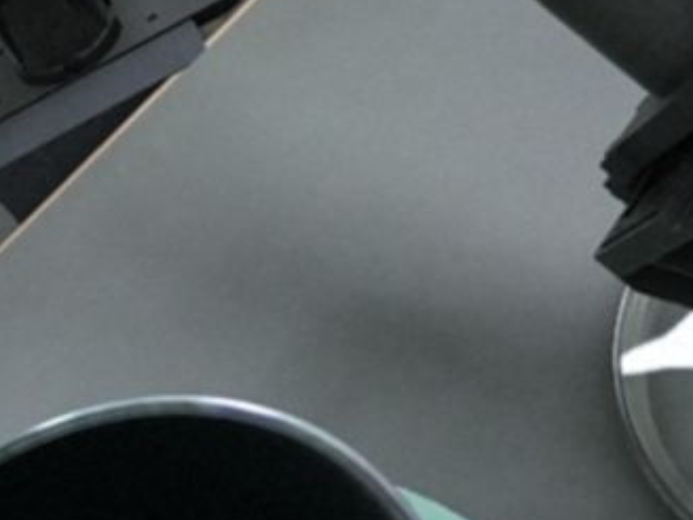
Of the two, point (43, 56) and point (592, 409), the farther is point (43, 56).
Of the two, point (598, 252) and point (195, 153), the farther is point (195, 153).
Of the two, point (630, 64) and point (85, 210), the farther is point (85, 210).
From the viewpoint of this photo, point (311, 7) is 66 centimetres away.
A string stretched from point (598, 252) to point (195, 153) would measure 30 centimetres.
